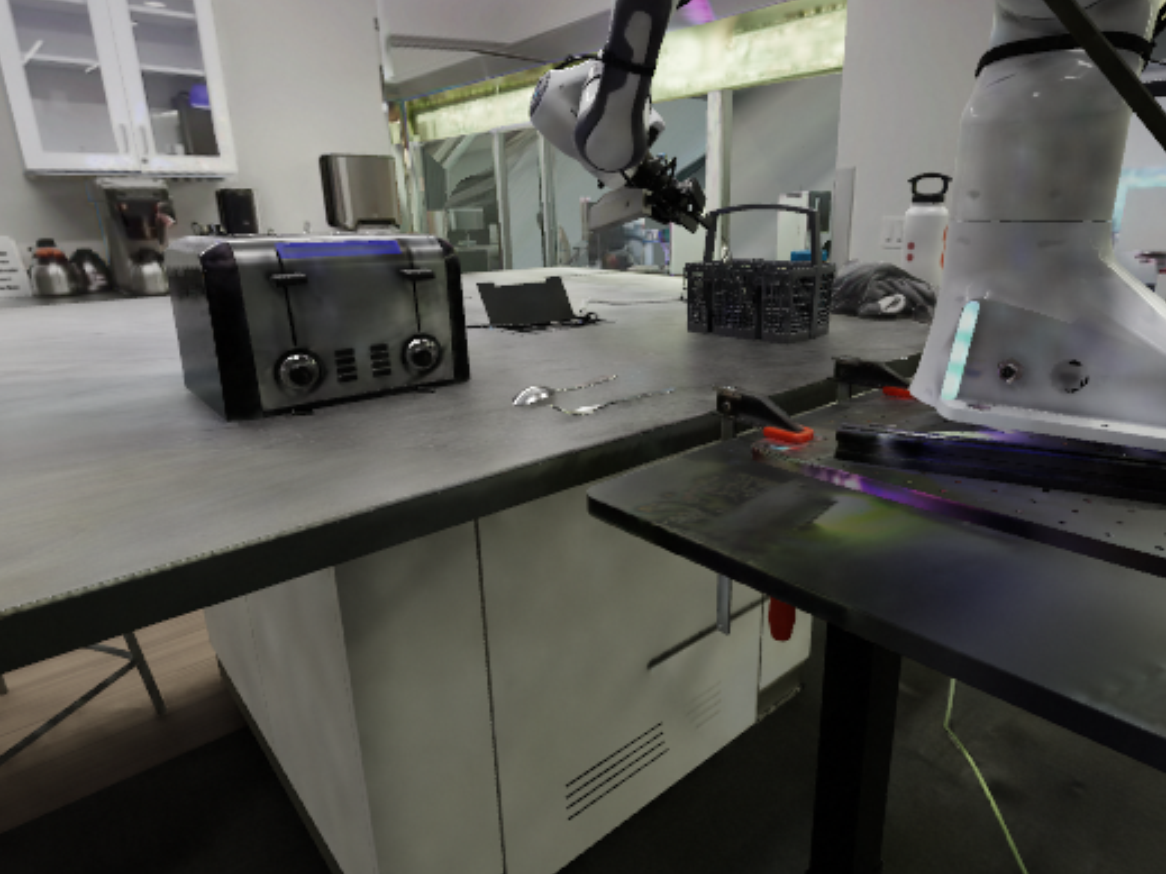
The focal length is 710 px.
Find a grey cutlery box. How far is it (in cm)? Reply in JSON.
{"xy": [782, 313], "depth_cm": 112.8}
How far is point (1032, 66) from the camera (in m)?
0.513
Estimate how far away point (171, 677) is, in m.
1.876
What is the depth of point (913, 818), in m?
1.417
